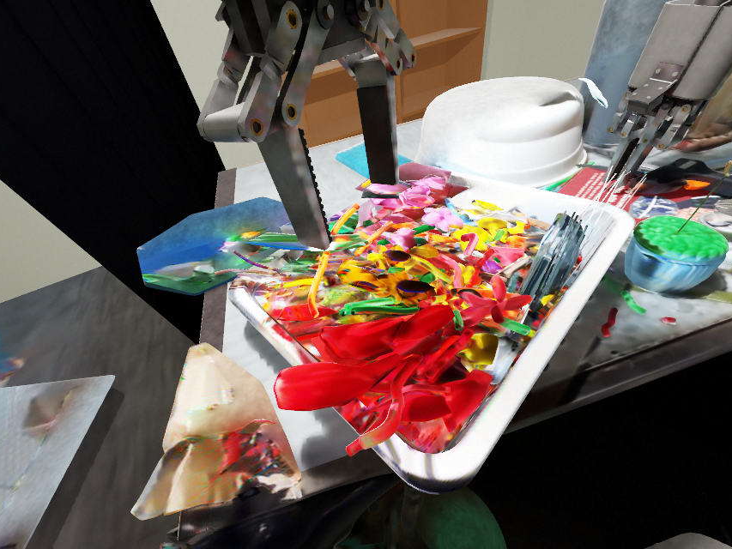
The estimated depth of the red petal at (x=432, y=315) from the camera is 0.245 m.
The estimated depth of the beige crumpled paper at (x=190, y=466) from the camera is 0.273 m.
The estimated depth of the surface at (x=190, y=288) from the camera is 0.455 m.
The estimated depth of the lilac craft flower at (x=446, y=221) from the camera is 0.310 m.
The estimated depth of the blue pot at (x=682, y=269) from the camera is 0.320 m.
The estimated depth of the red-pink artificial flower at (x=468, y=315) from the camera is 0.253 m.
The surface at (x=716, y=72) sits 0.343 m from the camera.
